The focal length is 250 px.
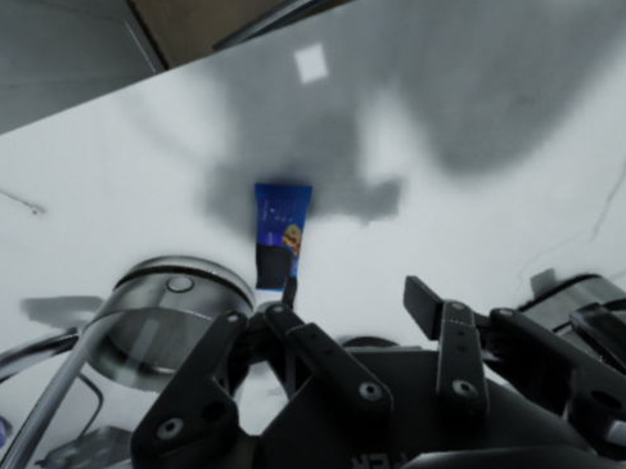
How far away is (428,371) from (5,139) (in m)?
0.312

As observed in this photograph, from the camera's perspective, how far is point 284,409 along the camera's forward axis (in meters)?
0.070

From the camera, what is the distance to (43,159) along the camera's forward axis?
0.200 metres

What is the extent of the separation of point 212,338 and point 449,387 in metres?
0.078

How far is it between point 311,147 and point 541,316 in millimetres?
368

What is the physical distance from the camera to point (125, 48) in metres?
0.653

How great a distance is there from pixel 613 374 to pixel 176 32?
1.208 meters

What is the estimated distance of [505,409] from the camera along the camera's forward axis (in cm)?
6.9

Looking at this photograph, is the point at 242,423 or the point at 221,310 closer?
the point at 221,310

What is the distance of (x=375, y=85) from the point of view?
0.608ft

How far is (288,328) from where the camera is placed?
99 mm

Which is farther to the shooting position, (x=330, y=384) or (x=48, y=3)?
(x=48, y=3)

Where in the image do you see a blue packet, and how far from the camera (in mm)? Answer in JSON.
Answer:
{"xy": [278, 265], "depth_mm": 261}

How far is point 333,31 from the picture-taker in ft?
0.543

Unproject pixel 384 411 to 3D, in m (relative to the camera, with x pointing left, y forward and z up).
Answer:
(-0.017, 0.061, -0.043)

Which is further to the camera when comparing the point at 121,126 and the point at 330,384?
the point at 121,126

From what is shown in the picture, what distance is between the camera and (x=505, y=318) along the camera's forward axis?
0.107 metres

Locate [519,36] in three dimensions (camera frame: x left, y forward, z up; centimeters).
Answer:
(-14.5, 17.4, 13.9)
